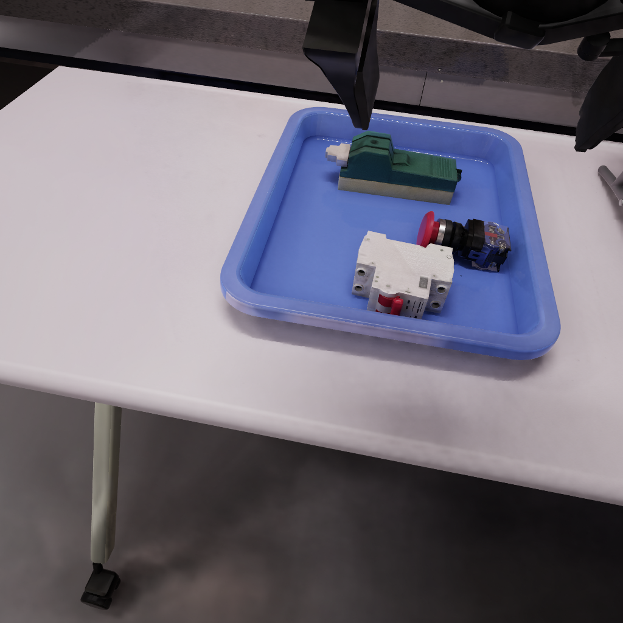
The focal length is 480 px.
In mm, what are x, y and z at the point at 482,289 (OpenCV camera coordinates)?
(148, -19, 417)

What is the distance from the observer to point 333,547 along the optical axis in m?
0.975

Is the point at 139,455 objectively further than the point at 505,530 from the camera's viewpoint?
Yes

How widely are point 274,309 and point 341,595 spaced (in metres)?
0.793

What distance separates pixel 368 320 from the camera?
1.138 feet

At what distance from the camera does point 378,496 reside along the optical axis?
3.440 ft

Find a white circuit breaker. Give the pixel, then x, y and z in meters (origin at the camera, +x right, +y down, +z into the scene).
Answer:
(403, 272), at (0.071, -0.030, 0.373)

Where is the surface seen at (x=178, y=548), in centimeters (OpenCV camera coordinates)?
(-26.6, 47.4, 96.0)

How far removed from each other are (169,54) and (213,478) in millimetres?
823

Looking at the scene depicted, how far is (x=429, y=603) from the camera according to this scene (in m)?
0.918

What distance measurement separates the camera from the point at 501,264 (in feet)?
1.443

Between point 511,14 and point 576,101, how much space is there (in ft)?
1.792

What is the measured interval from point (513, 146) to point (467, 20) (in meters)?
0.417

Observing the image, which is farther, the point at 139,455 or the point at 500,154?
the point at 139,455

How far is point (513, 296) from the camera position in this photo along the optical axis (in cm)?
40.7

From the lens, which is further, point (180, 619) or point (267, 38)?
point (180, 619)

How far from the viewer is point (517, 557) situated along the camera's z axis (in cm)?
98.1

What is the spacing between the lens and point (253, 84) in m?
0.667
